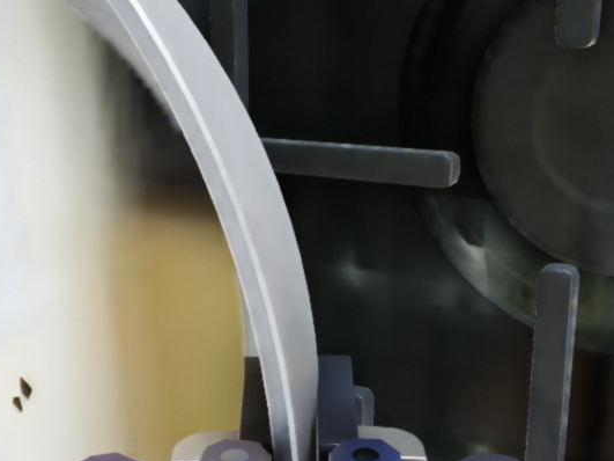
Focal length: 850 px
[INFO] depth at the stove grate located at (548, 365): 23 cm
[INFO] point-to-point distance the surface at (379, 191)–the surface at (179, 57): 16 cm
[INFO] the stove grate located at (548, 365)–the surface at (412, 403) distance: 8 cm
[INFO] the surface at (609, 73) distance to camera: 23 cm
[INFO] the surface at (84, 363) depth estimate: 24 cm
